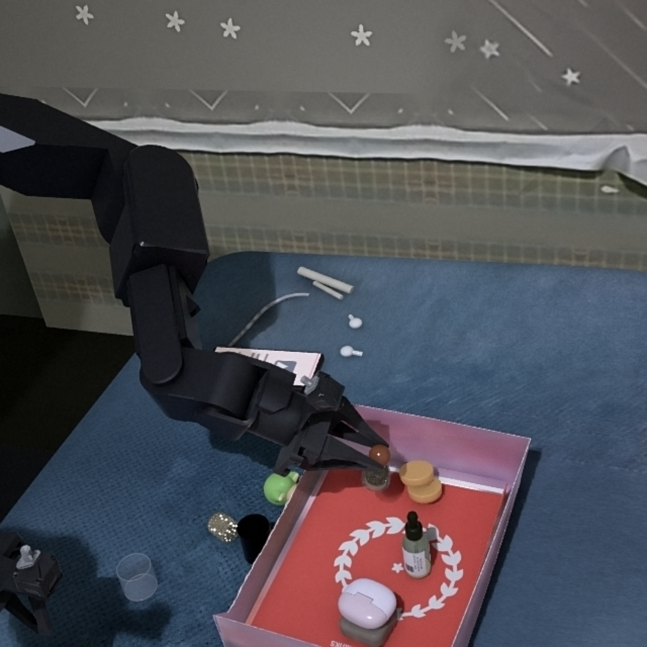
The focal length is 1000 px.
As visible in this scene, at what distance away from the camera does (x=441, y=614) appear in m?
1.00

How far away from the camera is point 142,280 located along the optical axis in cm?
107.0

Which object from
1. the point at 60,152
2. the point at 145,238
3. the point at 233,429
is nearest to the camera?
the point at 233,429

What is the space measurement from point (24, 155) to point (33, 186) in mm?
52

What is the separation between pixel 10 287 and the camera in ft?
7.64

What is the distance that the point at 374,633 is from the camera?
96.3cm

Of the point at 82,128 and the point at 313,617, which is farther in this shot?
the point at 82,128

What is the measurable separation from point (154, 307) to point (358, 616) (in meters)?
0.38

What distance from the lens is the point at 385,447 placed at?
3.411 ft

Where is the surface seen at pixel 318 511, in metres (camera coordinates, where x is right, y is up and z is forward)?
(-0.005, -0.212, 1.127)

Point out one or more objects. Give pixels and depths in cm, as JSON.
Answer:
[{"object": "off-white rods", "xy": [317, 279], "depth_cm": 148.5}, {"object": "small glass bottle", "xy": [416, 554], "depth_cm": 100.8}, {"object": "tan round lid", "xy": [420, 468], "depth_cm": 112.0}, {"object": "clear container", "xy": [136, 574], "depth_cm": 108.5}, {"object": "speckled glass container", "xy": [374, 481], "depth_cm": 105.3}, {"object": "black cup", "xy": [253, 541], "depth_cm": 105.3}]

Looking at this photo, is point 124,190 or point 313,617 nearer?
point 313,617

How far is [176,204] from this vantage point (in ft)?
3.66

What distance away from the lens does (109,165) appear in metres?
1.15

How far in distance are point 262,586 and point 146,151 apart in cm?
50.6

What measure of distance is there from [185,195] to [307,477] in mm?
349

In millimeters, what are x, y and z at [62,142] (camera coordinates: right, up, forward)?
(-297, 206, 1133)

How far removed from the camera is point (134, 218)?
1.08 metres
